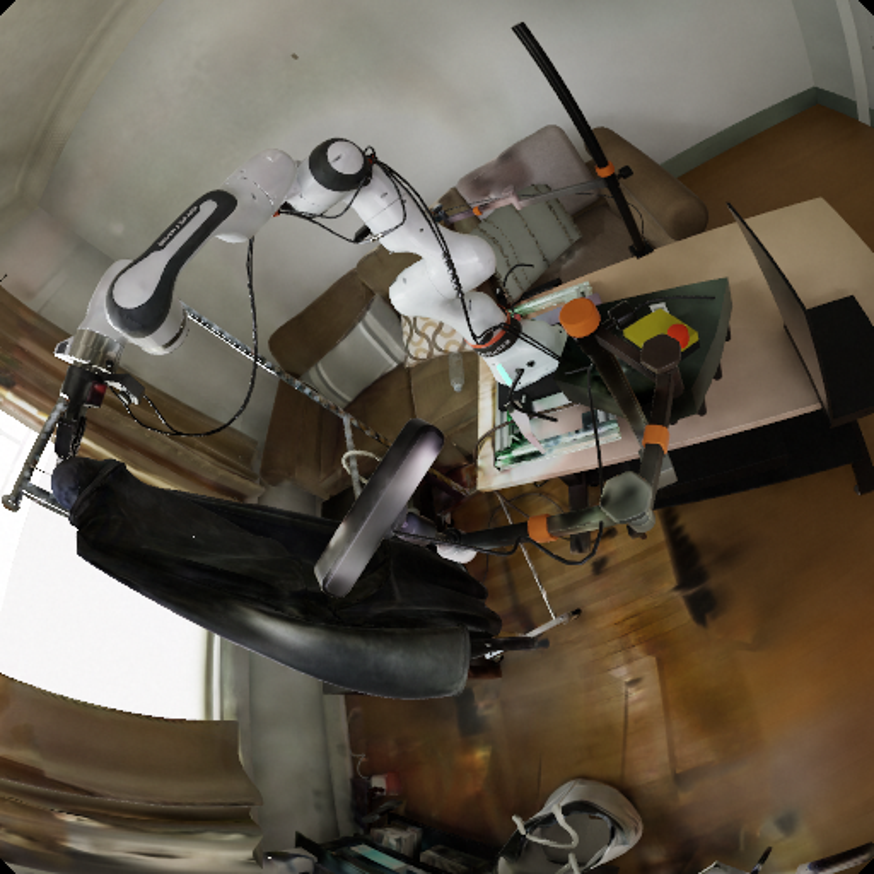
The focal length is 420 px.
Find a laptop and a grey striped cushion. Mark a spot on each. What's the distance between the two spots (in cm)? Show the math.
Laptop: pixel (833, 376), depth ≈ 54.5 cm
Grey striped cushion: pixel (378, 350), depth ≈ 206.7 cm
Difference in the image plane ≈ 111.4 cm
Depth difference = 206.7 − 54.5 = 152.2 cm
Distance = √(difference in the image plane² + depth difference²) = √(111.4² + 152.2²) = 188.6 cm
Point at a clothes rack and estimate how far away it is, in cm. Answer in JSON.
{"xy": [33, 492], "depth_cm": 39.5}
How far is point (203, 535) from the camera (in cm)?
58.4
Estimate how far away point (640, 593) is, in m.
1.312
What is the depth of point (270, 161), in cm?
55.2
